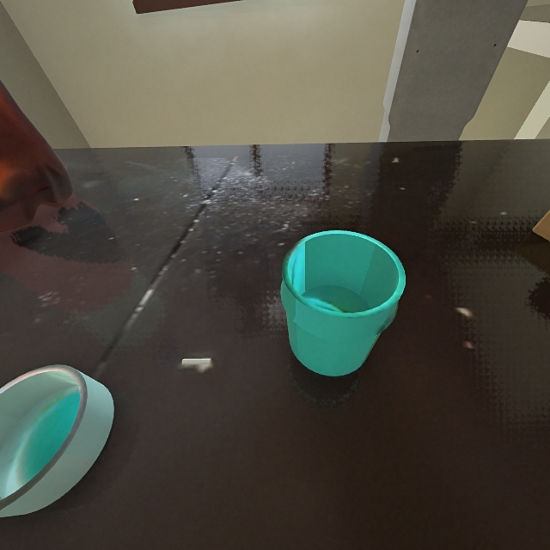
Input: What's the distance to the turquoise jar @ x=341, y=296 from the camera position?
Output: 9.1 centimeters
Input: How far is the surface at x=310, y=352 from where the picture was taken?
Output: 7.7 centimeters
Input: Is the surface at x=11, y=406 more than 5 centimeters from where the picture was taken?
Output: yes
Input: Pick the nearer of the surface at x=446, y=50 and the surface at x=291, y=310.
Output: the surface at x=291, y=310
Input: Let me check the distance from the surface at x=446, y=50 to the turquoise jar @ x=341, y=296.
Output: 67.2 centimeters
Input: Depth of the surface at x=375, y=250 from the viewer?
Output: 7.3 centimeters
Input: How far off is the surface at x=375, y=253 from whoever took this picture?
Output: 7.4 centimeters
